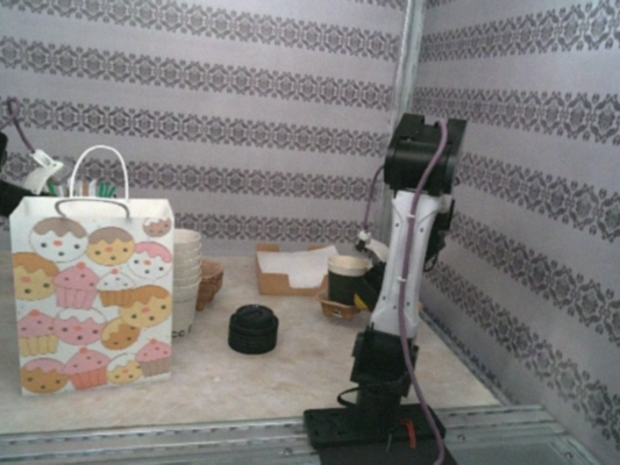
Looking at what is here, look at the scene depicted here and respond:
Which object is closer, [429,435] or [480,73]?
[429,435]

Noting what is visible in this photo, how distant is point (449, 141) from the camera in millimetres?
629

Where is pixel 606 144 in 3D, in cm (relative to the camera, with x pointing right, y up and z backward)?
(43.3, 12.8, -69.9)

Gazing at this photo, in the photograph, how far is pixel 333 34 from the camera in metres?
1.289

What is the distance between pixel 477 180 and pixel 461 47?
0.326 m

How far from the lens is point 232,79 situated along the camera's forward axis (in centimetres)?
127.4

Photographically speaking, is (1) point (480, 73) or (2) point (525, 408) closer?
(2) point (525, 408)

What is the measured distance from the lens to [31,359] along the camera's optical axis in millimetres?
694

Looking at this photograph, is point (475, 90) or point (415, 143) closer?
point (415, 143)

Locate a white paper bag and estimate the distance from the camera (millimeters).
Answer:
(119, 271), 698 millimeters

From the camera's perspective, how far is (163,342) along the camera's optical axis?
754 millimetres

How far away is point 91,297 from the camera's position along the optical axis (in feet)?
2.282

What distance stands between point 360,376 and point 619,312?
373mm

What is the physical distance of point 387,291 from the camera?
65.3 cm

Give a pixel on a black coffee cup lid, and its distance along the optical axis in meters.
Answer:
(240, 322), 0.872 meters

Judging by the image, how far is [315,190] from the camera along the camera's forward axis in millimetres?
1406

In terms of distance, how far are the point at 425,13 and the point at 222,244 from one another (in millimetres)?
838

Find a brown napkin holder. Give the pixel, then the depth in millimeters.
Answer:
(269, 280), 1112 millimeters

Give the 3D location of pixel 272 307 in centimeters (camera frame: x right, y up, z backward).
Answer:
(-8.1, -16.4, -106.7)

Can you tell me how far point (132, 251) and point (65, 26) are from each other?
0.765 meters
